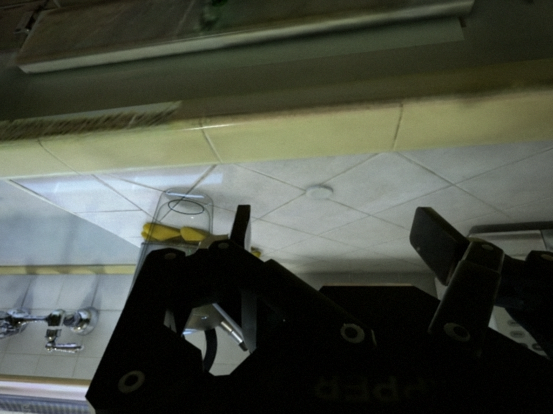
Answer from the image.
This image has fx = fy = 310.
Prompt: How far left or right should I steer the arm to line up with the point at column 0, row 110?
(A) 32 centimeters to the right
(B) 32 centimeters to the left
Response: (B) 32 centimeters to the left

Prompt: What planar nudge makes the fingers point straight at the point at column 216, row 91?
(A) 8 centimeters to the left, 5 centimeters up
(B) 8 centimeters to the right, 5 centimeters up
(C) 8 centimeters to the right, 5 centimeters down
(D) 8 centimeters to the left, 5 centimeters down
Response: (A) 8 centimeters to the left, 5 centimeters up

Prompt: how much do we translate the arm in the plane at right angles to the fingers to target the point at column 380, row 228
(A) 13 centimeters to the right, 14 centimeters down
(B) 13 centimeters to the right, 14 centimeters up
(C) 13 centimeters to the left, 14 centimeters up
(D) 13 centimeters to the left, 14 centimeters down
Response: (A) 13 centimeters to the right, 14 centimeters down

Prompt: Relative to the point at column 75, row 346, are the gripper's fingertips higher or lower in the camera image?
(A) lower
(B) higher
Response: (B) higher

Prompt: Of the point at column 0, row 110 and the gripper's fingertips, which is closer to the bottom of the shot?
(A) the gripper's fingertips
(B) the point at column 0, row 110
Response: (A) the gripper's fingertips

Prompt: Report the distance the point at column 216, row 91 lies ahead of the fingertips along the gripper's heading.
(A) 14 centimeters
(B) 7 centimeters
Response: (A) 14 centimeters

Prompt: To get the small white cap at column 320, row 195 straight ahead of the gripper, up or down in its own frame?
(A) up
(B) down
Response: (B) down

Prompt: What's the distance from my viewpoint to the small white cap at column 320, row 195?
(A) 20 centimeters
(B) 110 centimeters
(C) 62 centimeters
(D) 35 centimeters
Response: (D) 35 centimeters

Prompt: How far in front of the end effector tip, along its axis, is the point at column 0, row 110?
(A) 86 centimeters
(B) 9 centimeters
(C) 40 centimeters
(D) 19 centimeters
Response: (D) 19 centimeters

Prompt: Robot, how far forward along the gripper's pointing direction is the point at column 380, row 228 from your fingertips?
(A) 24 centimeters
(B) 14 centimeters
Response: (A) 24 centimeters

